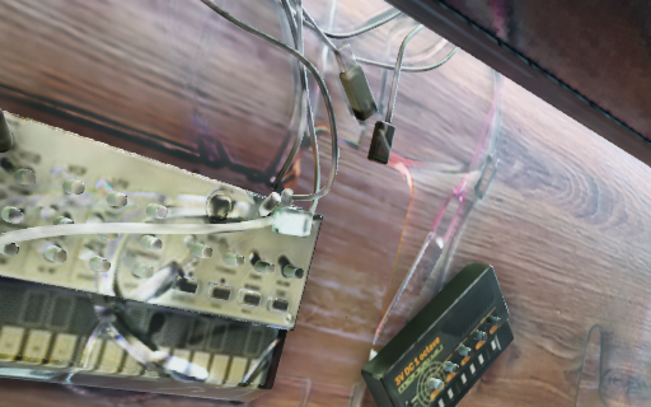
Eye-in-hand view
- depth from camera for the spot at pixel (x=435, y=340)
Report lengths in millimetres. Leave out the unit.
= 429
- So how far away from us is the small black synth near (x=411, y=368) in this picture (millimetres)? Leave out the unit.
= 418
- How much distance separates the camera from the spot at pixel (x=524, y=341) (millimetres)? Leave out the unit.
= 520
